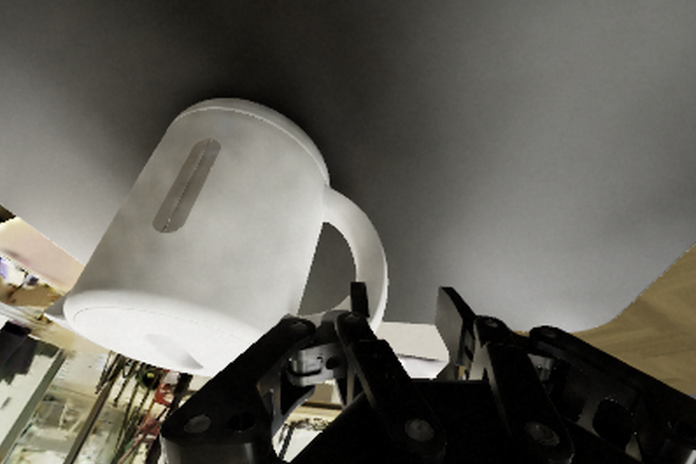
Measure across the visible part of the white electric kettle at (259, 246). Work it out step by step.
Actual size ≈ 17.9 cm
Opposite edges: (176, 370), (321, 155)
Apparent size = √((321 − 176)² + (370 − 155)²) = 259 px
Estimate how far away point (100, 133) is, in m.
0.281
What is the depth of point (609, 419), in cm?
10.6
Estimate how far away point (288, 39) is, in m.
0.200
